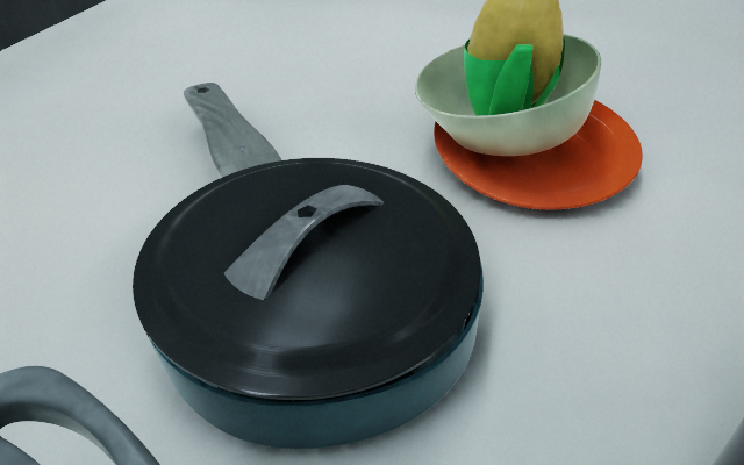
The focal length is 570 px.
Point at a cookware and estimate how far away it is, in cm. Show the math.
Pixel: (249, 243)
Endpoints: (132, 279), (480, 279)
Span in pixels = 480 - 132 = 348 px
Physical span ~ 10.9 cm
Distance from the camera = focal length * physical span / span in pixels = 570 * 10.9 / 348 = 17.9 cm
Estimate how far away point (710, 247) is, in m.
0.238
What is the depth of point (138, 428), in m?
0.172
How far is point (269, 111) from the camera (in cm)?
32.1
